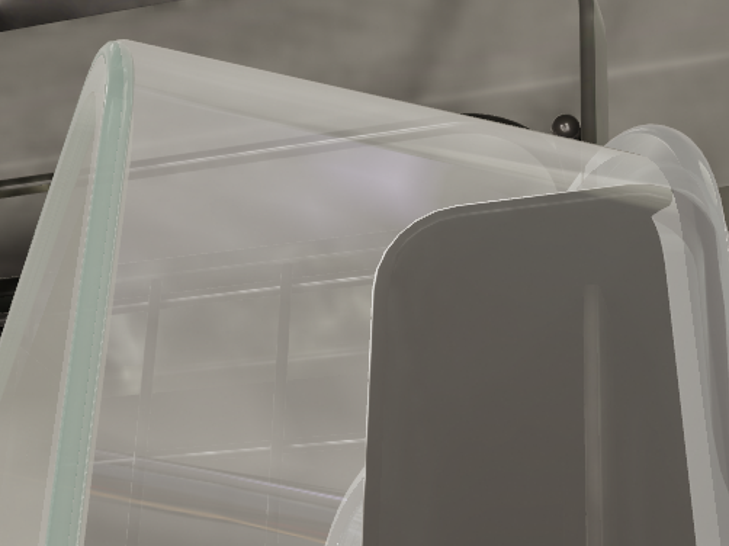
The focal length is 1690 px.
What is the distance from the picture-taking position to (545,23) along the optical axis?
305 mm

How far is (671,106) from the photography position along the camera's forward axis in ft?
1.074

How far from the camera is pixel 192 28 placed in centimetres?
30.8

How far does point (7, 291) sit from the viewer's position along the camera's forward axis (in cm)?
33.7

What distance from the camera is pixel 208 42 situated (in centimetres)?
31.2

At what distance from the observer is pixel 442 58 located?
315mm

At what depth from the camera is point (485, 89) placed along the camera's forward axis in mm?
323

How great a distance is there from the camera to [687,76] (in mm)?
318

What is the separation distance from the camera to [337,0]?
0.300m
